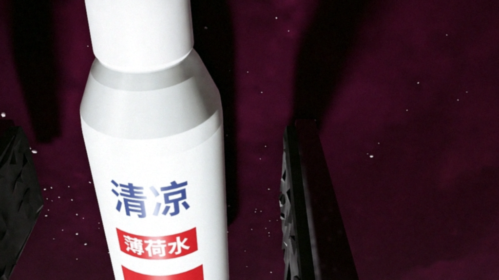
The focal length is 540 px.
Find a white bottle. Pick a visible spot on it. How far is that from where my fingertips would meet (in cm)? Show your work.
Where the fingertips would meet: pixel (158, 165), depth: about 11.9 cm
White bottle: pixel (154, 130), depth: about 9.6 cm
Ahead = object depth - fingertip depth = 9.6 - 11.9 = -2.3 cm
Right of the fingertips: about 0.3 cm
Down from the fingertips: about -0.7 cm
Distance = sqrt(ahead^2 + right^2 + down^2) = sqrt((-2.3)^2 + 0.3^2 + (-0.7)^2) = 2.4 cm
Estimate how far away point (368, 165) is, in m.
0.135
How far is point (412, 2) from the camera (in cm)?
11.1
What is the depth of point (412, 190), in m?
0.140
